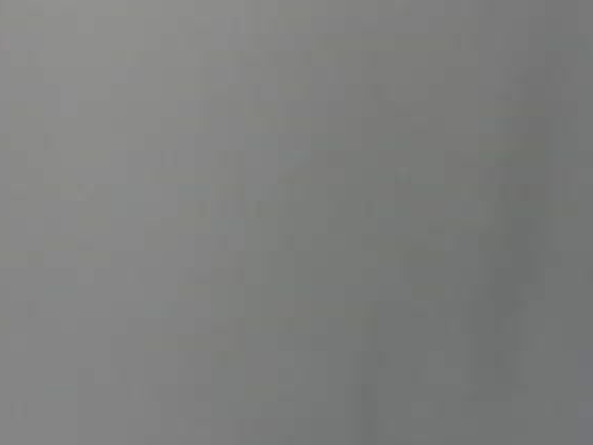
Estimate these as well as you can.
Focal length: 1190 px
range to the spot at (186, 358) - 41.6 cm
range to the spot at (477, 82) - 43.0 cm
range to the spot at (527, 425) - 40.4 cm
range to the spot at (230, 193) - 42.7 cm
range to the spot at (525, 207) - 41.9 cm
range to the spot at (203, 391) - 41.3 cm
